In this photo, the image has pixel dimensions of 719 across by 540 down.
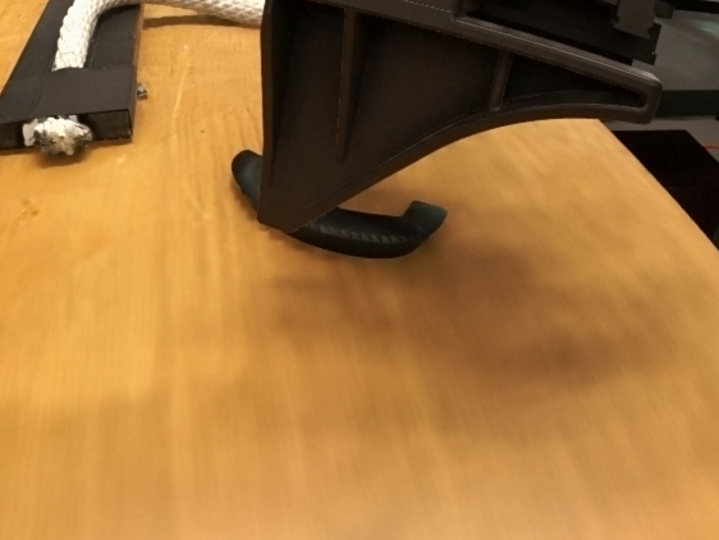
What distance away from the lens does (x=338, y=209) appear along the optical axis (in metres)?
0.22

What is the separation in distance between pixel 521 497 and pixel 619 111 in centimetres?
10.0

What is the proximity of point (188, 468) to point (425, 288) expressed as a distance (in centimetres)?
10.0

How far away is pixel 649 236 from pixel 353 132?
0.483 feet

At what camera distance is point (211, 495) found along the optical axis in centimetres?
15.2

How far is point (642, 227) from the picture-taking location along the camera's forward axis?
0.25 m

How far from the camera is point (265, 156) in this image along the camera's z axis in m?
0.18

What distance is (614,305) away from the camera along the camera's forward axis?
0.712 ft

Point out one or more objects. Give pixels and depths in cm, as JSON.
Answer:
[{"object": "white braided rope", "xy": [74, 31], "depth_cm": 29.6}, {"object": "black curved band", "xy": [353, 225], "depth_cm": 21.7}]

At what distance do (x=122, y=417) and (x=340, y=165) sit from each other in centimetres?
9.5

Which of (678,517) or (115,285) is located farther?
(115,285)

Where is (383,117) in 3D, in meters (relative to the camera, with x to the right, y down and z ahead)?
(0.007, -0.041, 0.169)

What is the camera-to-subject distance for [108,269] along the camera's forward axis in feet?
0.68

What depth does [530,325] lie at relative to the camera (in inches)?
8.14

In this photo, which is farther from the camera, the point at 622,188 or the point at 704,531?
the point at 622,188

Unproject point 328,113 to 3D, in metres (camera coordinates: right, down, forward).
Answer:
(-0.008, -0.044, 0.173)

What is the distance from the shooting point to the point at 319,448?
6.54 inches

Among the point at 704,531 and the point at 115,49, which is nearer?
the point at 704,531
